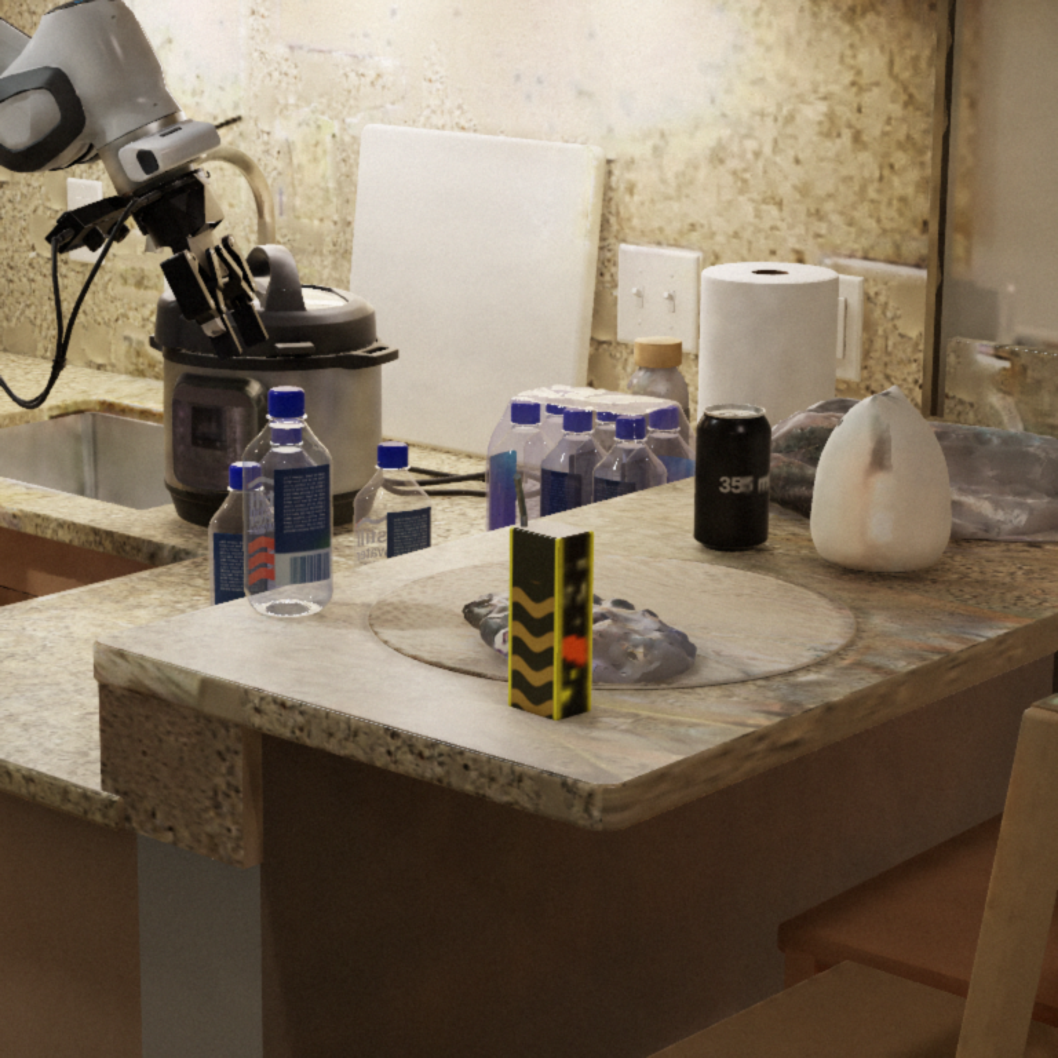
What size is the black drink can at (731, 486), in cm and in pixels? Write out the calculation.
True size: about 13.4 cm
Edges: (730, 552), (734, 403)
Size in pixels = sqrt((734 - 730)^2 + (552 - 403)^2) = 149 px
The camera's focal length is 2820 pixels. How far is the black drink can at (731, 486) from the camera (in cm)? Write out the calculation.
Depth = focal length * true size / size in pixels = 2820 * 13.4 / 149 = 253.6 cm
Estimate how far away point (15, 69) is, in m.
2.557
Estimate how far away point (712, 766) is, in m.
1.942
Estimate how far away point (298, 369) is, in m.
2.948
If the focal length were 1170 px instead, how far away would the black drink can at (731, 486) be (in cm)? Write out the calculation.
Depth = focal length * true size / size in pixels = 1170 * 13.4 / 149 = 105.2 cm
